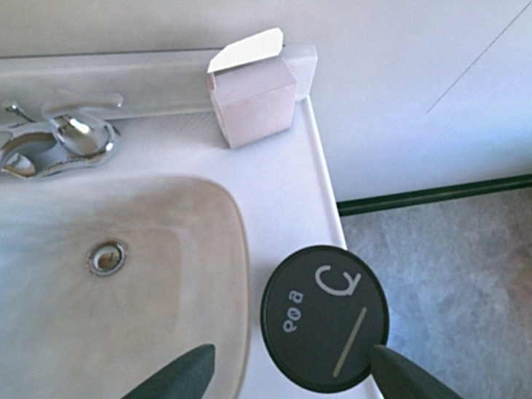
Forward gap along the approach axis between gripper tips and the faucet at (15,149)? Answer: The forward offset of the faucet at (15,149) from the gripper's fingertips along the approach axis is 8.7 cm.
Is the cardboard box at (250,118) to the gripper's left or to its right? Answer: The cardboard box at (250,118) is positioned to the gripper's left.
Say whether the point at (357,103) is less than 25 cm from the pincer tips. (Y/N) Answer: N
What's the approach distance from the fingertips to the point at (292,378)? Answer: The approach depth from the fingertips to the point at (292,378) is about 0.7 cm.
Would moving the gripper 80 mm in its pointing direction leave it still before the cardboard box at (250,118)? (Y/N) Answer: Y
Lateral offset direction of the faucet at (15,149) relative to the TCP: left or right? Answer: To grasp the faucet at (15,149), the jaws have to slide left.
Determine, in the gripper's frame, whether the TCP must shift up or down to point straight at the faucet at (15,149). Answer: To aim directly at the faucet at (15,149), the end effector must shift, in its own frame, up.
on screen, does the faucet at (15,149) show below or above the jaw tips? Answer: The faucet at (15,149) appears above the jaw tips in the image.
